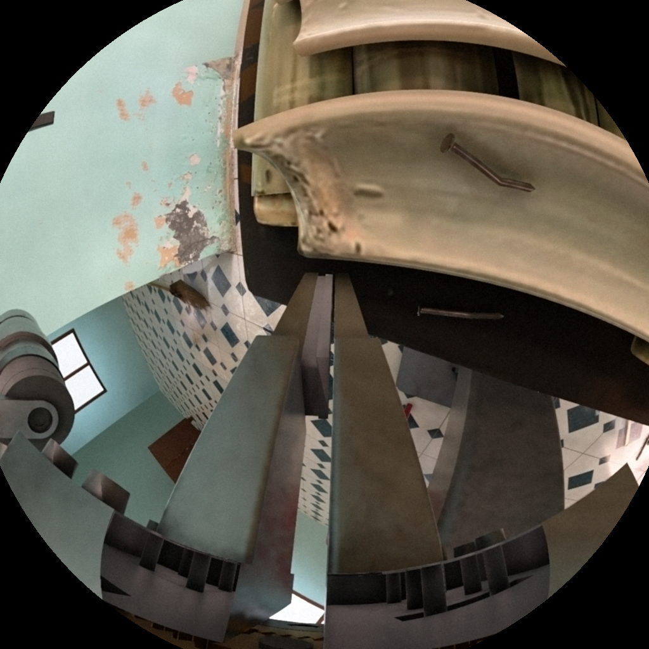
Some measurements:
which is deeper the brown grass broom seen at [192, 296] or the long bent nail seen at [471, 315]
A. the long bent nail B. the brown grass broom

B

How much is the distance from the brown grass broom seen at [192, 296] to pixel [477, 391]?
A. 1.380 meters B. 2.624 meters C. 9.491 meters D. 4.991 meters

A

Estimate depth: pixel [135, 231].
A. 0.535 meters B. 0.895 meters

A

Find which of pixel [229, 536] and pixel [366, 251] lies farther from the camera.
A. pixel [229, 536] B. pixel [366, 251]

B

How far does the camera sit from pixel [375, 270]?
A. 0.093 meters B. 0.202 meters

A

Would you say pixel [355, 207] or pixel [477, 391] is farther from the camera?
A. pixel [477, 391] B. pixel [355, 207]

A

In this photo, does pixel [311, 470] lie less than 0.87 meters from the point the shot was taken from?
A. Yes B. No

B

